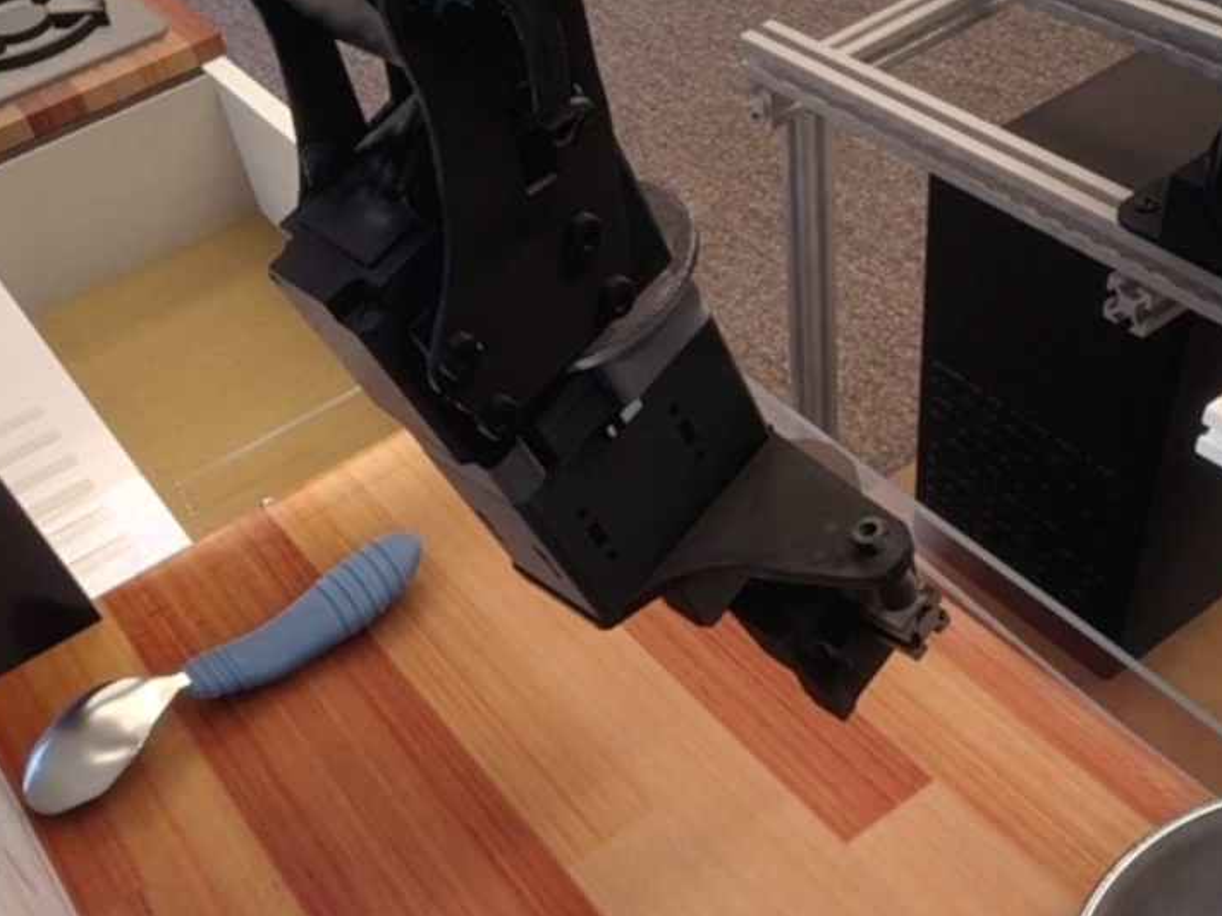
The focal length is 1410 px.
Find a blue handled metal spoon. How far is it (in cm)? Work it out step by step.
Position in the image: (287, 643)
Edges: (24, 786), (417, 537)
Size in the image = √((417 - 24)² + (786 - 537)²) = 465 px
Actual size ≈ 13.0 cm
Depth = focal length × actual size / size in the image = 1410 × 13.0 / 465 = 39.4 cm
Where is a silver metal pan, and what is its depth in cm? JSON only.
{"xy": [1186, 906], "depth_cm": 29.4}
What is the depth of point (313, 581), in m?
0.438
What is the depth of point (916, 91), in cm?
59.2
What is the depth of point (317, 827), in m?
0.376
